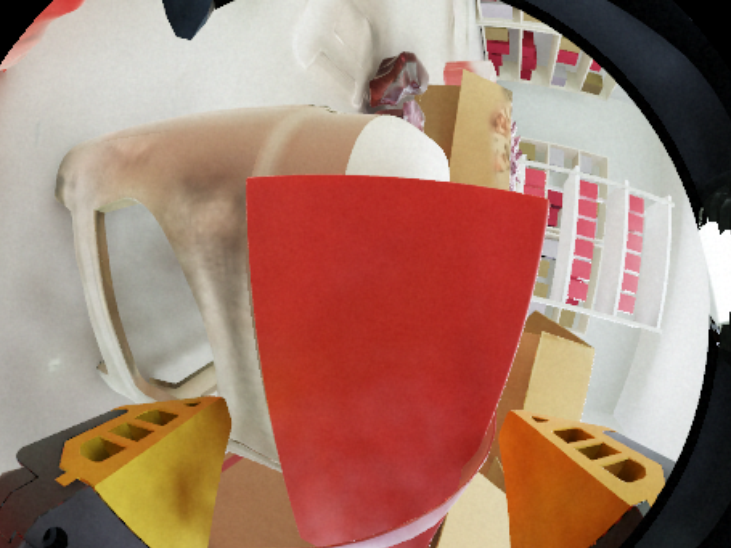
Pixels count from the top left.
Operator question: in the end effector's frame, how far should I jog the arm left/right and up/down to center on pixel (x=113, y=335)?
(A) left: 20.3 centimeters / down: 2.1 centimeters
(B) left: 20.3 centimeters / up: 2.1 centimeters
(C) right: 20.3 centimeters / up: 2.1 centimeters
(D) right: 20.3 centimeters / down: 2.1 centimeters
A
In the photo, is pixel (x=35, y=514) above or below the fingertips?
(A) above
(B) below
B
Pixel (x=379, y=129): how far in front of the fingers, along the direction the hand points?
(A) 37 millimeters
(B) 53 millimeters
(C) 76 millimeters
B
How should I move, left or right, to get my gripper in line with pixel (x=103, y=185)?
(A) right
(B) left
B
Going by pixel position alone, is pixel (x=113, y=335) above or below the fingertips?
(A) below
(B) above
B
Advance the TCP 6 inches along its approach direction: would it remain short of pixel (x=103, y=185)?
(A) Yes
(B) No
B
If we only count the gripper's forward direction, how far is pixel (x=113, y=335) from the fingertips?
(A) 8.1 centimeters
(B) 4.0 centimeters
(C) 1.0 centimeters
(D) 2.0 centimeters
A
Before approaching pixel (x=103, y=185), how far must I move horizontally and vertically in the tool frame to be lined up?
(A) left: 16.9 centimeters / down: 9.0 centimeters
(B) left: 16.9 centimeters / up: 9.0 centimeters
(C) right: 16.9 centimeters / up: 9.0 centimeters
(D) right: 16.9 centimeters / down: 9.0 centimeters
B
